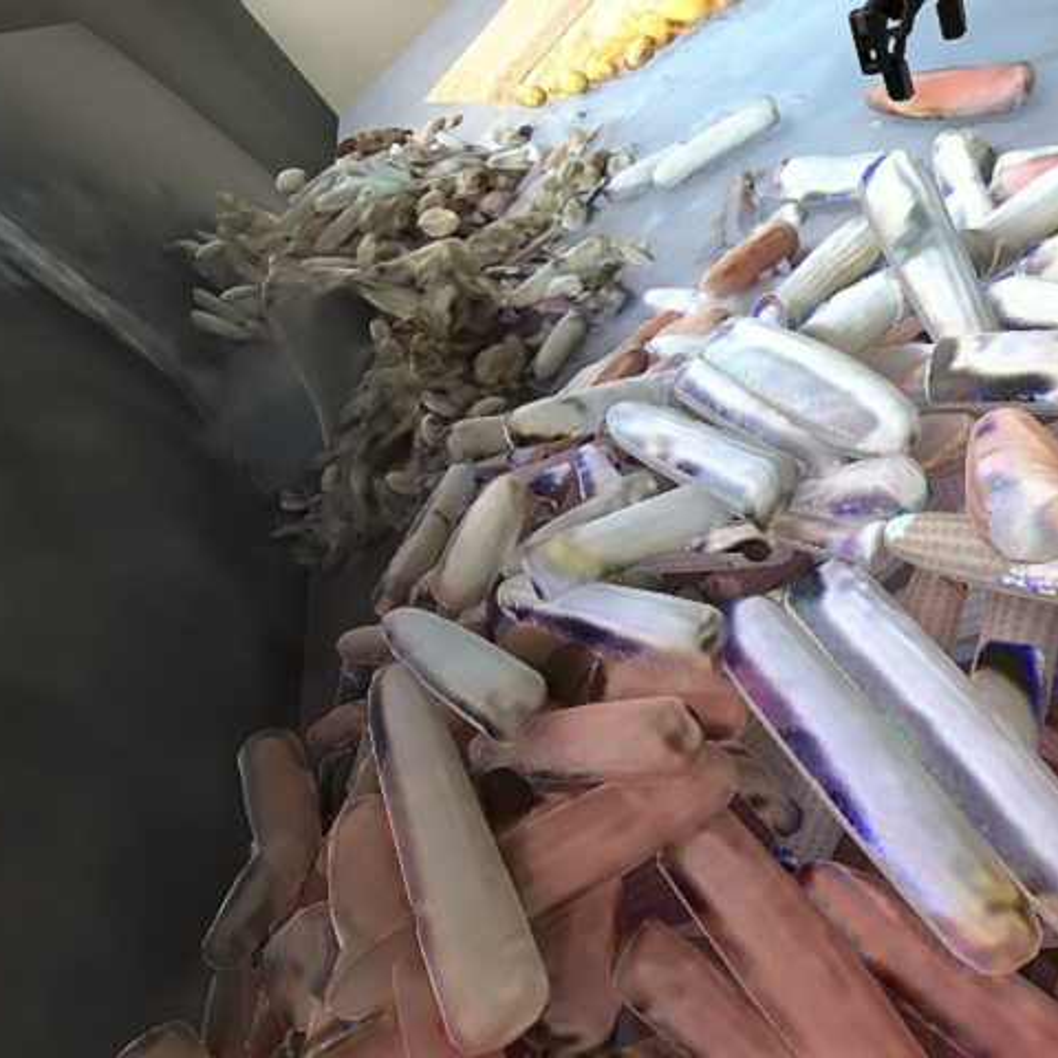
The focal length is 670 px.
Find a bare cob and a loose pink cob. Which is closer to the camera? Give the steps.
Bare cob: pixel (887, 417), depth ≈ 33.6 cm
Loose pink cob: pixel (979, 93), depth ≈ 65.6 cm
Compare the depths: 33.6 < 65.6
Closer to the camera: bare cob
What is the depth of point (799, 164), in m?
0.729
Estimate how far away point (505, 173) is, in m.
1.326
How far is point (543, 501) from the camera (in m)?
0.555
